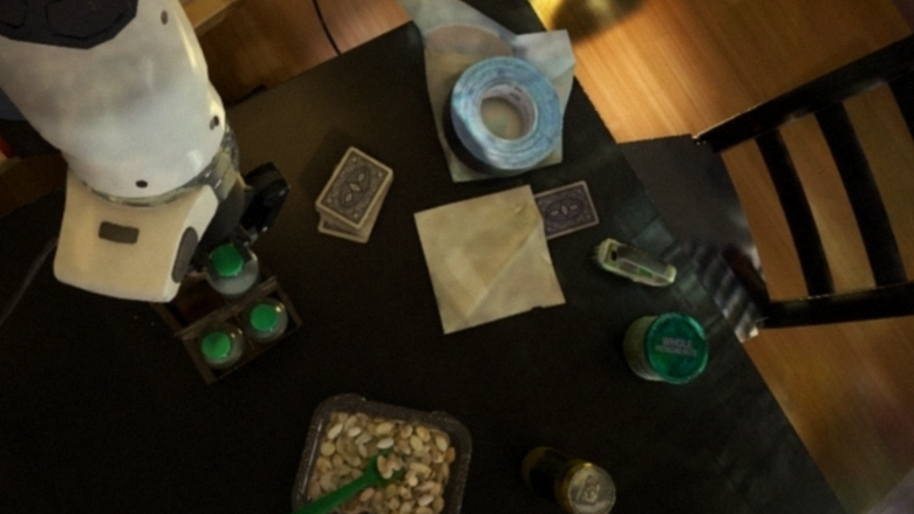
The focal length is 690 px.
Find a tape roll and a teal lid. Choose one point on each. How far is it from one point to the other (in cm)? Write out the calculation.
Tape roll: pixel (493, 72), depth ≈ 90.6 cm
Teal lid: pixel (672, 356), depth ≈ 87.4 cm
Offset across the image ≈ 42.9 cm
Depth offset = 90.6 − 87.4 = 3.2 cm
Distance = √(offset across the image² + depth offset²) = √(42.9² + 3.2²) = 43.0 cm
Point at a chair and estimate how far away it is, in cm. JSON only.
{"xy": [724, 266], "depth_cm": 132.0}
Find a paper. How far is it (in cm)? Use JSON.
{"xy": [465, 31], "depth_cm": 94.8}
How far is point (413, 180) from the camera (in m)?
0.903
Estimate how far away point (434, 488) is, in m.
0.782
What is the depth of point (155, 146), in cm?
33.1
